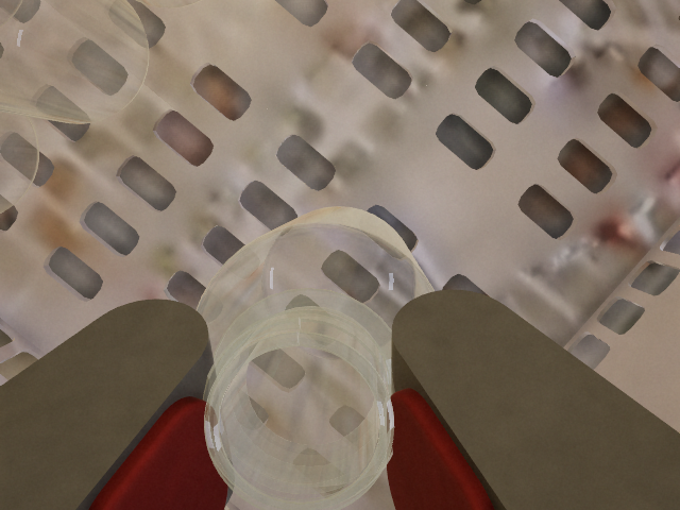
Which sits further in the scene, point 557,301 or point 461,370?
point 557,301

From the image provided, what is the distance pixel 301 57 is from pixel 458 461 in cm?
23.1

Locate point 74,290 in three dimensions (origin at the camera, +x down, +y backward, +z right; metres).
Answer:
(0.014, -0.320, -0.106)

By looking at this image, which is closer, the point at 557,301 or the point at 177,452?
the point at 177,452

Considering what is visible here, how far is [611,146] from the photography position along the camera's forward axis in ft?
1.01

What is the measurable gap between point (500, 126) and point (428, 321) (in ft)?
0.67

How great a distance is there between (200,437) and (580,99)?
238 millimetres

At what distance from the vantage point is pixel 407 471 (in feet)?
0.38

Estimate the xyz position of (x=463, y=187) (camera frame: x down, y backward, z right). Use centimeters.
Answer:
(-2.6, -31.1, 4.8)

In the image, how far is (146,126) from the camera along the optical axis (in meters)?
0.31

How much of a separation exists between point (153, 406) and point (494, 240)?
22.4 centimetres

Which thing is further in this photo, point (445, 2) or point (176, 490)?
point (445, 2)

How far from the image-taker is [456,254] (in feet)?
1.03

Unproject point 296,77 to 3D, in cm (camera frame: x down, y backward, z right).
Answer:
(-6.8, -30.6, -1.6)

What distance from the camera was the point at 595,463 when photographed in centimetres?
9.8

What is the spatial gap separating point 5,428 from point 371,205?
0.22m

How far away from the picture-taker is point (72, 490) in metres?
0.10

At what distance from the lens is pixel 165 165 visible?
310 millimetres

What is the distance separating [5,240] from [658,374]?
24.1 cm

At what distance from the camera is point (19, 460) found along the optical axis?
10.1cm

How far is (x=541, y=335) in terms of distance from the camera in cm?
11.6
